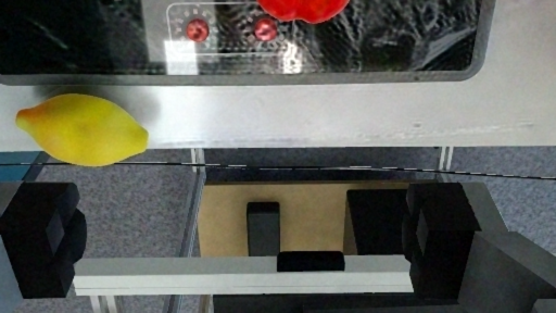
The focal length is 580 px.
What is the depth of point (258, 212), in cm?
102.4
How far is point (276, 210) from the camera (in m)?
1.027
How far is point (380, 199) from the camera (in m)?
1.010
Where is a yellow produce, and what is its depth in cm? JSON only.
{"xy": [112, 133], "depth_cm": 31.0}
